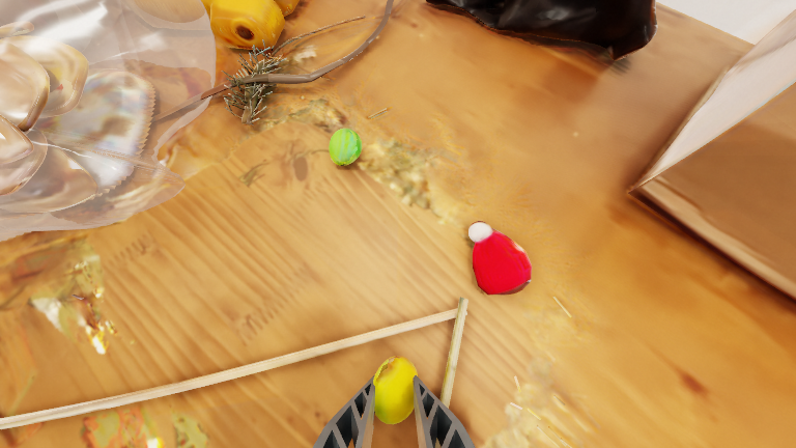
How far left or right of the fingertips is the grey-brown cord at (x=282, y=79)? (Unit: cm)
9.9 centimetres left
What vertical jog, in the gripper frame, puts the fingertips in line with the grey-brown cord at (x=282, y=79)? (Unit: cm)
19.2 centimetres up
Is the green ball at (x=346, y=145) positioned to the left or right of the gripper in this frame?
left
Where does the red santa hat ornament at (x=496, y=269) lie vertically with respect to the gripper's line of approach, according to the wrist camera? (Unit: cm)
5.1 centimetres up
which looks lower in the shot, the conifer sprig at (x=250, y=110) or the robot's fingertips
the robot's fingertips
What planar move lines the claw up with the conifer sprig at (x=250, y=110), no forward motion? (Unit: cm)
12.5 centimetres left; 16.5 centimetres up
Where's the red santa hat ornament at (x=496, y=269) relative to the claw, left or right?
right
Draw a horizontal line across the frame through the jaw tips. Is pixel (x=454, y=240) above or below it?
above
